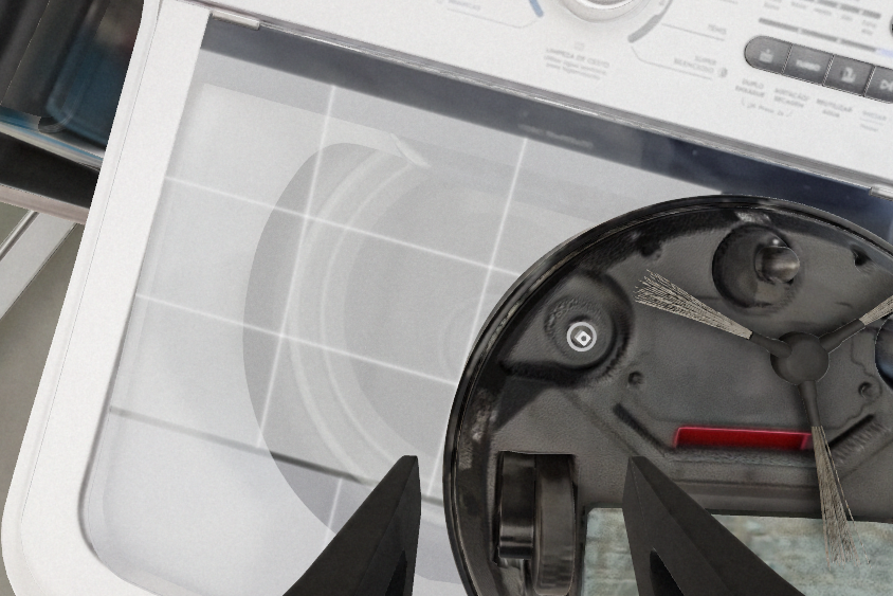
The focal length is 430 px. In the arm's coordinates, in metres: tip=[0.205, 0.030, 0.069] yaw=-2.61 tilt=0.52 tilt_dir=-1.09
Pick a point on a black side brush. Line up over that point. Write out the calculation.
Black side brush: pixel (793, 360)
Where the gripper would land: (497, 382)
Error right in the picture ≈ 0.139 m
Error up in the picture ≈ 0.012 m
Picture right, in the arm's axes = (cos(yaw), sin(yaw)) = (cos(-2.61), sin(-2.61)) = (-0.862, -0.507)
Picture up, in the arm's axes = (-sin(yaw), cos(yaw)) = (0.507, -0.862)
Move = error right × picture right + error up × picture up = 0.139 × (-0.862, -0.507) + 0.012 × (0.507, -0.862) = (-0.114, -0.081) m
Goal = tip + move = (0.205, 0.030) + (-0.114, -0.081) = (0.091, -0.051) m
Length of the move = √((-0.114)² + (-0.081)²) = 0.140 m
Lined up before moving (within 0.02 m)? 0.140 ≥ 0.02, so no
